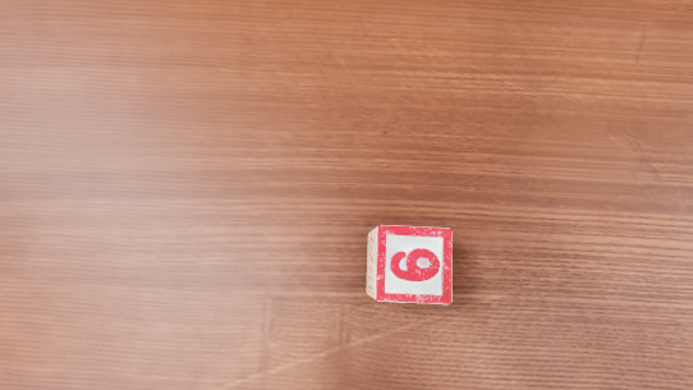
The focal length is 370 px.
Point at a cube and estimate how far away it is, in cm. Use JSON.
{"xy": [414, 273], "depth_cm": 14.2}
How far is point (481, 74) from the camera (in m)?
0.182
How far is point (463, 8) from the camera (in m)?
0.186
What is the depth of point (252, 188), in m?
0.177
